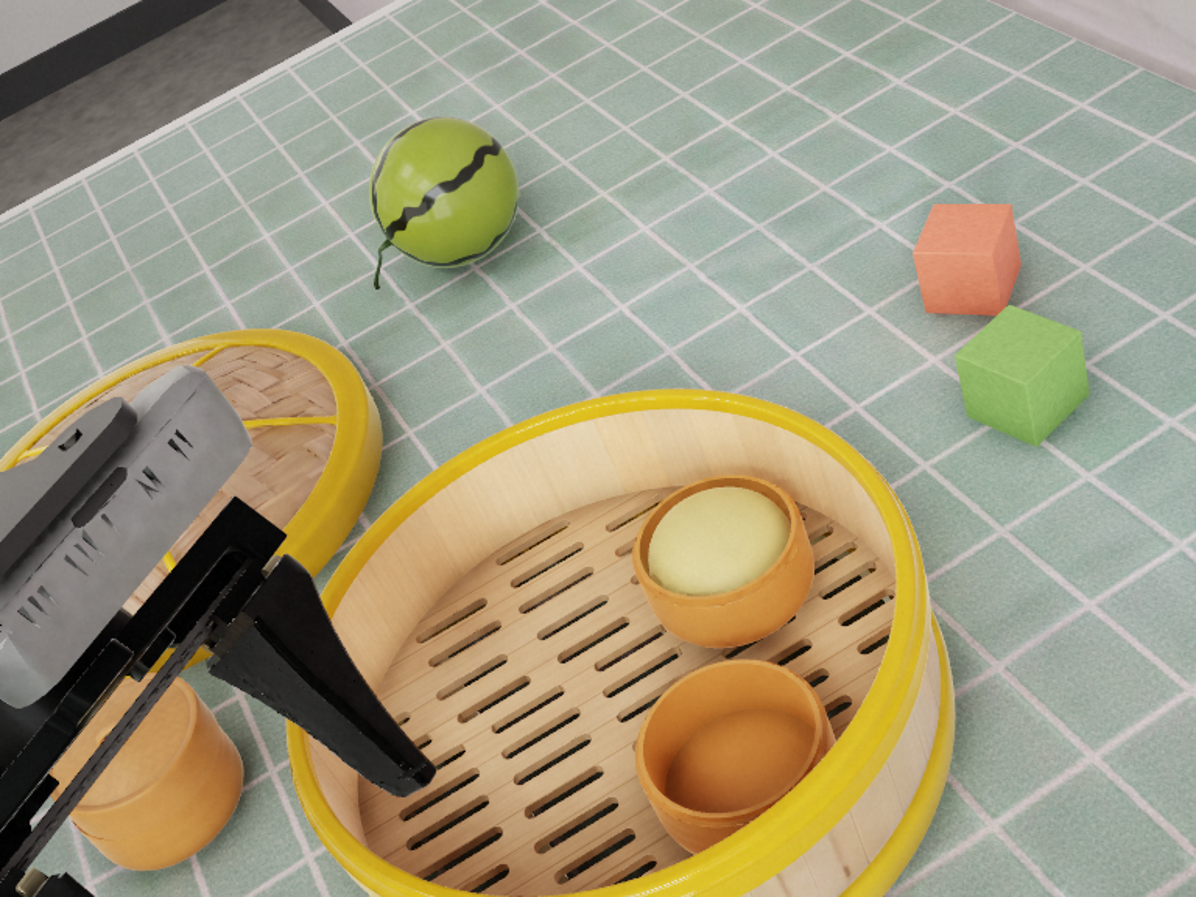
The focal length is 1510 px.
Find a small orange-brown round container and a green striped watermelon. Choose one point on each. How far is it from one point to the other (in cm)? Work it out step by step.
Small orange-brown round container: at (740, 625), depth ≈ 51.4 cm
Green striped watermelon: at (474, 203), depth ≈ 74.1 cm
Difference across the image ≈ 21.2 cm
Depth difference = 74.1 − 51.4 = 22.7 cm
Distance = √(difference across the image² + depth difference²) = √(21.2² + 22.7²) = 31.1 cm
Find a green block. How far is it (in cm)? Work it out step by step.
Pixel: (1020, 346)
Edges: (962, 347), (1083, 400)
Size in pixels = √((1083 − 962)² + (400 − 347)²) = 132 px
Physical size ≈ 5.2 cm
Depth = focal length × physical size ÷ size in pixels = 1510 × 5.2 ÷ 132 = 59.5 cm
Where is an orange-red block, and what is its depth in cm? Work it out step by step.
Pixel: (958, 237)
Edges: (967, 204), (967, 314)
Size in pixels = 314 − 204 = 110 px
Physical size ≈ 4.6 cm
Depth = focal length × physical size ÷ size in pixels = 1510 × 4.6 ÷ 110 = 63.1 cm
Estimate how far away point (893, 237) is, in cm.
69.3
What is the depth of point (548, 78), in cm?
90.6
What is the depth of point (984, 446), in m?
0.583
